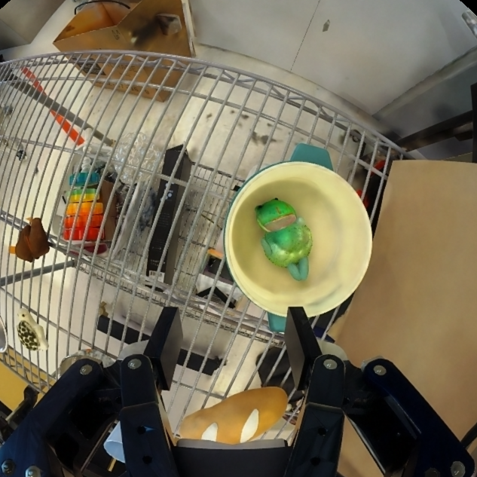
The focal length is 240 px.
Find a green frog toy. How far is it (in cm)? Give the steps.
Location: (287, 240)
Edge pixels: (271, 200), (302, 280)
Size in the image = sqrt((302 - 271)^2 + (280 - 200)^2) = 86 px
True size: about 7.8 cm
Depth = focal length * true size / size in the image = 240 * 7.8 / 86 = 21.8 cm
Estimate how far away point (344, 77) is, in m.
0.705
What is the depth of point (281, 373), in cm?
94.0
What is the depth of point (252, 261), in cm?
23.9
